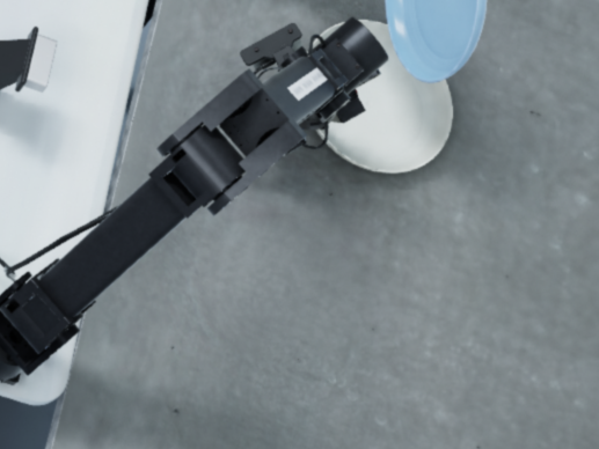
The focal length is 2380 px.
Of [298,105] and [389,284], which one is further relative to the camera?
[389,284]

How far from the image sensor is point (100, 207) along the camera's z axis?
2618 millimetres

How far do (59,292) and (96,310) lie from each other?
20.3 centimetres

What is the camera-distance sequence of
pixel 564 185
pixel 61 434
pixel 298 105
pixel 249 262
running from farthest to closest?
pixel 564 185 > pixel 249 262 > pixel 61 434 > pixel 298 105

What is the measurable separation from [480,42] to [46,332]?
0.792 metres

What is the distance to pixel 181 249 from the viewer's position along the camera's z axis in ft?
8.668

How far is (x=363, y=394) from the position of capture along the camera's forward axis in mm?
2668

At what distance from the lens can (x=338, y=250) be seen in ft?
8.946

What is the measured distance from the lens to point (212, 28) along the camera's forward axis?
277.1cm

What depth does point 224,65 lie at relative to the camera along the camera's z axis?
2.758m

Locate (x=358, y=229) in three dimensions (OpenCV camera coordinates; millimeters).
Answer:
(68, 6, 2748)

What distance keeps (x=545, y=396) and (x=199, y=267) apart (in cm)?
44.3

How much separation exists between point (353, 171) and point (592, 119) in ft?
1.166

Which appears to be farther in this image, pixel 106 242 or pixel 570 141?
pixel 570 141

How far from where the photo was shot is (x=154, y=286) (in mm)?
2611

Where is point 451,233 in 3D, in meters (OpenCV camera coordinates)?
(0.179, 0.010, 2.800)

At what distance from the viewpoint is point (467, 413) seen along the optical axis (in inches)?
106.89

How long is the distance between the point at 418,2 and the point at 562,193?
0.319 meters

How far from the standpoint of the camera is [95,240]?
91.85 inches

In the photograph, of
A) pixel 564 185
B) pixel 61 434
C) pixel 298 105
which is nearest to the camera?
pixel 298 105

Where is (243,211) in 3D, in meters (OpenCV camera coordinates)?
(-0.063, -0.015, 2.694)

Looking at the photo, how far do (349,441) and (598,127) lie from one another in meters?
0.573
